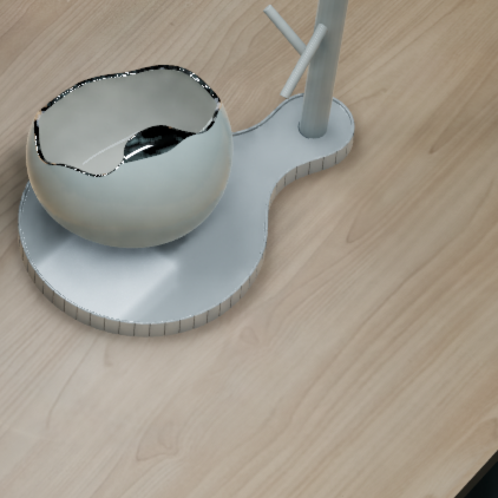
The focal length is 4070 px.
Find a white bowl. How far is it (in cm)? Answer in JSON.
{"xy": [174, 132], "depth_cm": 266.4}
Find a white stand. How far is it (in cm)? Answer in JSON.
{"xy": [210, 262], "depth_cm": 272.9}
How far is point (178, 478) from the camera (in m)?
2.645
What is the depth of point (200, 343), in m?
2.707
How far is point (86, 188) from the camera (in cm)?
266.2
